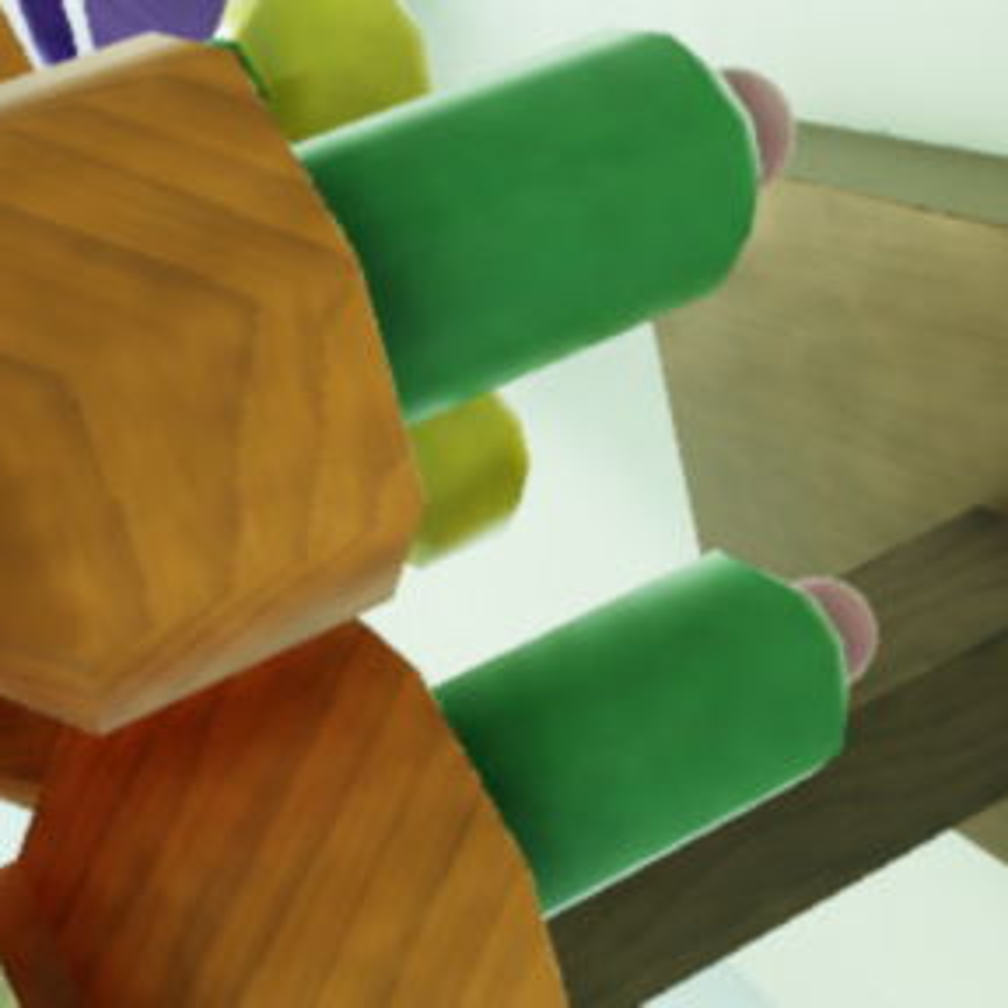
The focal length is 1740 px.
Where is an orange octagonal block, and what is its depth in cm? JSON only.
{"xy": [71, 330], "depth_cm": 9.8}
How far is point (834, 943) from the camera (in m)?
0.357
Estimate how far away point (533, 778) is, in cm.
13.5
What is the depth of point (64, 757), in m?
0.132
